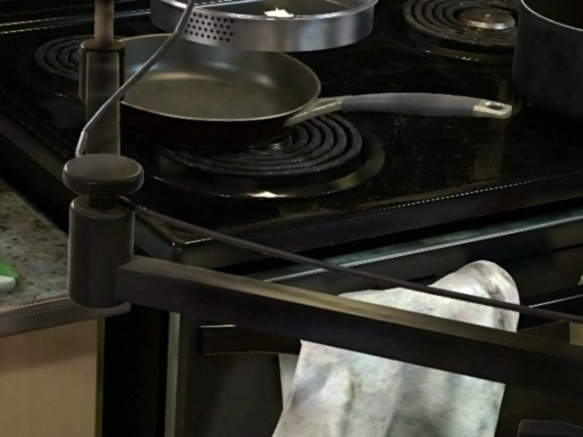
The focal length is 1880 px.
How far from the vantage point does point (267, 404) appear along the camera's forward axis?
155.2 cm

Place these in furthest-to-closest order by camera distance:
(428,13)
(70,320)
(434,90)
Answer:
(428,13), (434,90), (70,320)

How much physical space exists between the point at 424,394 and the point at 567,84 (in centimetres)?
35.3

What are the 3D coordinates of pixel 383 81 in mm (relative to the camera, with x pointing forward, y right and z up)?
(1866, 92, 136)

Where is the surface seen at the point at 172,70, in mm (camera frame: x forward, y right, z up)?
(1757, -111, 139)

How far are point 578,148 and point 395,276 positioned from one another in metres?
0.258

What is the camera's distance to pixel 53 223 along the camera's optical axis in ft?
5.337

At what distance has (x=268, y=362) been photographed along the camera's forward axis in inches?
60.43

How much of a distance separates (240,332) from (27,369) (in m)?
0.181

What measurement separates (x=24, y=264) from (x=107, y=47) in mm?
382

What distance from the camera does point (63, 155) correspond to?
1.612 meters

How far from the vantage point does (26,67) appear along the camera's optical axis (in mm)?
1821

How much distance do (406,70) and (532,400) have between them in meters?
0.379

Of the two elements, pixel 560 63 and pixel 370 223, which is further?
pixel 560 63

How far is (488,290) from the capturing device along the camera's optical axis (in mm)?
1552

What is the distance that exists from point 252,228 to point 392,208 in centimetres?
13.1

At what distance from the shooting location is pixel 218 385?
1.516m

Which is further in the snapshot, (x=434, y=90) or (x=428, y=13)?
(x=428, y=13)

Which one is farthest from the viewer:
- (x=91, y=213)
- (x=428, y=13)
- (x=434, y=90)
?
(x=428, y=13)

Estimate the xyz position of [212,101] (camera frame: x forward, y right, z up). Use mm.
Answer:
(1716, -72, 107)

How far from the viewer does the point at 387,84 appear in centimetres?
185.9

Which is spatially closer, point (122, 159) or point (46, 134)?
point (122, 159)

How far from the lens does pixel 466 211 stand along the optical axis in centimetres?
159.7
